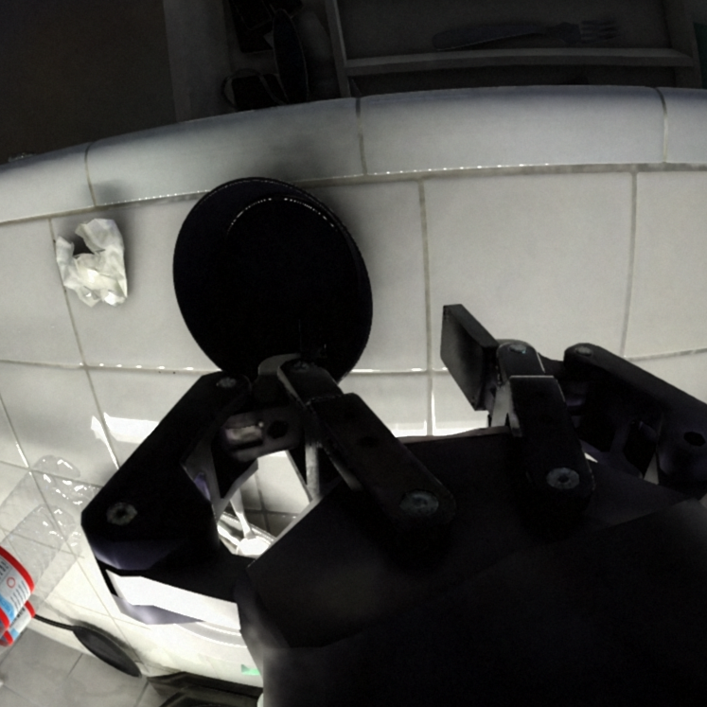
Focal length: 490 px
(1) How much farther than pixel (563,34) is pixel (132,41) from the camera?
1) 2882 mm
2) 677 mm
3) 1397 mm
Solution: 2
(2) Find the depth of pixel (631,481).
1) 83 mm
2) 295 mm
3) 157 mm
Solution: 1
(3) Would pixel (687,9) be farther from the viewpoint than pixel (644,446)?
1) No
2) Yes
Solution: 2
(4) Give me the direct distance from pixel (687,9) to pixel (631,481).
1) 196 mm
2) 400 mm
3) 280 mm
Solution: 2
(5) What's farther from the viewpoint: pixel (566,16) or pixel (188,523)?
1) pixel (566,16)
2) pixel (188,523)
Solution: 1
(6) What is the true 3D distance from pixel (188,523) to pixel (644,446)?
1) 235 mm
2) 110 mm
Solution: 2
